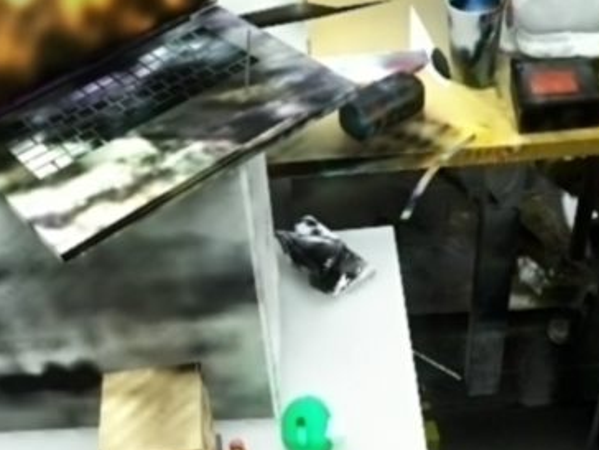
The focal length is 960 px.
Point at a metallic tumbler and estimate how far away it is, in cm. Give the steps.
Pixel: (469, 58)
Opposite edges: (448, 35), (500, 35)
Apparent span = 500 - 448 = 52 px
Real span ~ 7.4 cm
Depth = focal length * real span / apparent span = 960 * 7.4 / 52 = 136.6 cm
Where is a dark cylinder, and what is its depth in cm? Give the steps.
Pixel: (384, 109)
Opposite edges: (340, 125), (423, 84)
Apparent span = sqrt((423 - 340)**2 + (125 - 84)**2) = 93 px
Real span ~ 13.2 cm
Depth = focal length * real span / apparent span = 960 * 13.2 / 93 = 136.3 cm
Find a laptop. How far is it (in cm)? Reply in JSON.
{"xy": [73, 66], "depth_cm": 107.8}
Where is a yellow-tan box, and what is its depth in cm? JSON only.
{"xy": [162, 409], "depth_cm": 111.1}
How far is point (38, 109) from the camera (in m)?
1.06
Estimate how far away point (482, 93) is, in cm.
145.2
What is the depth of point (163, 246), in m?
1.05
